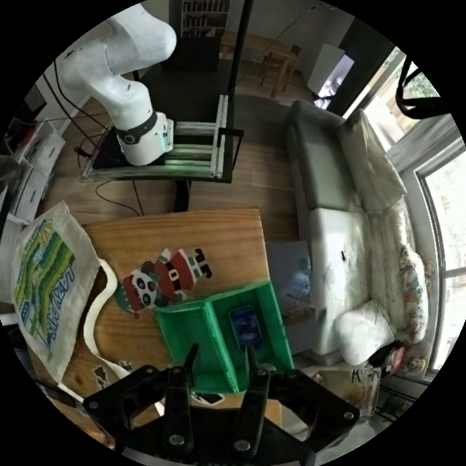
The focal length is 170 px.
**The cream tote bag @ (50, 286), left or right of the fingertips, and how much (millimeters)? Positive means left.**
317

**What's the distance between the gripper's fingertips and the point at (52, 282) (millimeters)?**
319

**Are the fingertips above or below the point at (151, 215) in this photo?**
below

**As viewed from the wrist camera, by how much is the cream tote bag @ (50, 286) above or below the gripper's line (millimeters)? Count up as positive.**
15

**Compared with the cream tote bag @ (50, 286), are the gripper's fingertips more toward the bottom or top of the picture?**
bottom

